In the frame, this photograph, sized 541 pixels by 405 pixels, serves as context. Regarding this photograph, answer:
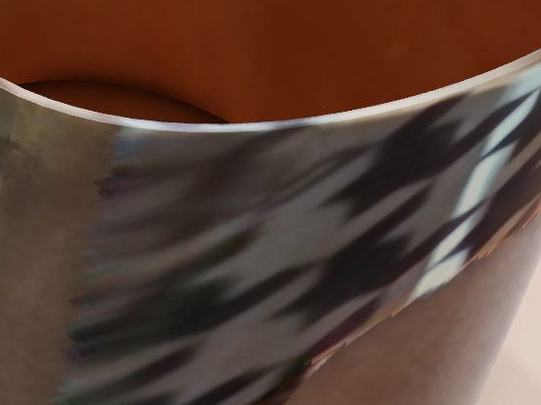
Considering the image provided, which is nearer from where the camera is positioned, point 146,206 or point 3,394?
point 146,206

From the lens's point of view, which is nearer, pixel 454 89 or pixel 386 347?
pixel 454 89

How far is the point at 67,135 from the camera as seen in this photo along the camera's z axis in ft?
1.146

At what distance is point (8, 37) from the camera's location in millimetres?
499

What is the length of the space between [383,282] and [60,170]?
0.198 ft

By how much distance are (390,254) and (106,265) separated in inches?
1.73

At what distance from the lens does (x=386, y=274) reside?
1.278 ft

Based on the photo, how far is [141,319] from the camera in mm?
381

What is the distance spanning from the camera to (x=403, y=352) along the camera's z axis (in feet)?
1.357

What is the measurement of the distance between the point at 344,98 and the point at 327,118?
141 millimetres

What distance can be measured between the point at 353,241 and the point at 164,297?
0.029m

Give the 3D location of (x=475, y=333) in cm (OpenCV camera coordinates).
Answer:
(3.4, 2.2, 42.7)

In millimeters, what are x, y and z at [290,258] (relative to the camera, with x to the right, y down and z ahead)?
(3, 8, 376)

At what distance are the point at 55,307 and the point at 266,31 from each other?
127mm

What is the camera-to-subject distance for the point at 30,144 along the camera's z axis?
35.3 centimetres

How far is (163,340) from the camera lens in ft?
1.266

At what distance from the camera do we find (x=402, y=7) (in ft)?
1.532

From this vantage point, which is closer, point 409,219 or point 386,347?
point 409,219

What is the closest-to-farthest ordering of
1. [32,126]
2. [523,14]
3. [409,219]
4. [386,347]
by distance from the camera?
[32,126], [409,219], [386,347], [523,14]

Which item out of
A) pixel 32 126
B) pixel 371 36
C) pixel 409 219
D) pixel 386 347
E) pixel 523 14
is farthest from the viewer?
pixel 371 36

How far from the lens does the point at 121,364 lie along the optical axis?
0.390 m

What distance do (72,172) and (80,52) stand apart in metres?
0.157

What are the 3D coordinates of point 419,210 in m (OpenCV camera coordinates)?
(0.022, 0.001, 0.379)
